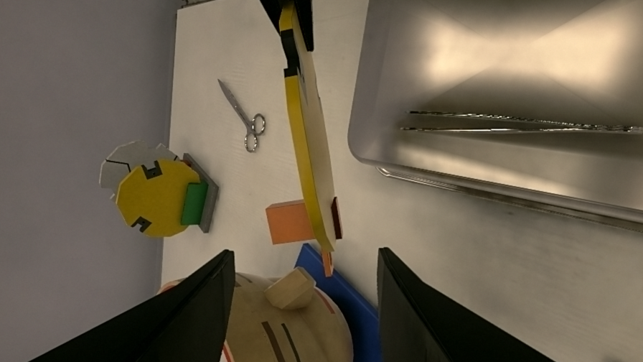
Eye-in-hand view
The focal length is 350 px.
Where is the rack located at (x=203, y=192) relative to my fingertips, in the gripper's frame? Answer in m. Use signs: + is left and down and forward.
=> +0.173, +0.036, +0.409
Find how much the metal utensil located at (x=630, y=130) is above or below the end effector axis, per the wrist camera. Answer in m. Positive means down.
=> -0.053
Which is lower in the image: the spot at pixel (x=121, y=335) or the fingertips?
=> the spot at pixel (x=121, y=335)
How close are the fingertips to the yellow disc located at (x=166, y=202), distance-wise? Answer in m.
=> 0.445
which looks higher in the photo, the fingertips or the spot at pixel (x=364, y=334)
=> the fingertips
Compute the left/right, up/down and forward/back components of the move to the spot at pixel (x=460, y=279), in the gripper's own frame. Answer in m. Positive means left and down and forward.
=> -0.106, +0.053, +0.130
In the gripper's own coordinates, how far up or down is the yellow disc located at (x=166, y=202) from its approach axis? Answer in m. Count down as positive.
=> +0.046
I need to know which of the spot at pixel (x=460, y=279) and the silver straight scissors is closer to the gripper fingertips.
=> spot at pixel (x=460, y=279)
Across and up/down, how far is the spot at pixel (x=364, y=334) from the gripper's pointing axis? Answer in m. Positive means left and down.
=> -0.042, +0.122
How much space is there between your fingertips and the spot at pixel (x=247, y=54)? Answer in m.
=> 0.417
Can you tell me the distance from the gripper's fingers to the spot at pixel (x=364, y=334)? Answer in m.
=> 0.211
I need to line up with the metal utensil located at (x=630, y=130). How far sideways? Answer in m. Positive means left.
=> -0.134
